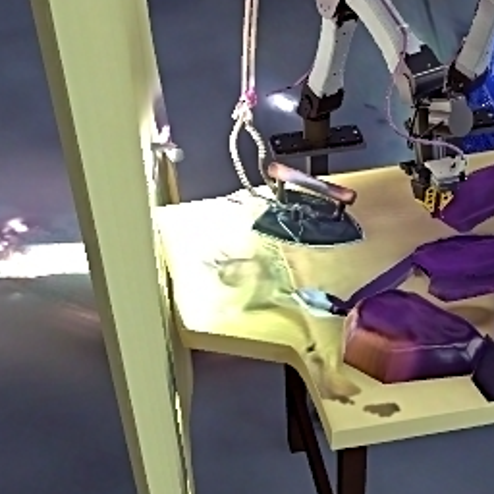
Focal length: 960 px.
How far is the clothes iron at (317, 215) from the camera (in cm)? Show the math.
Physical span: about 22.1 cm
Edges: (258, 195), (362, 230)
Apparent span = sqrt((362 - 258)^2 + (230 - 195)^2) = 110 px
Distance = focal length * physical span / apparent span = 960 * 22.1 / 110 = 192.9 cm
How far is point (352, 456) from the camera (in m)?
1.700
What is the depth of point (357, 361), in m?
1.636
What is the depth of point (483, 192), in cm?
184.8
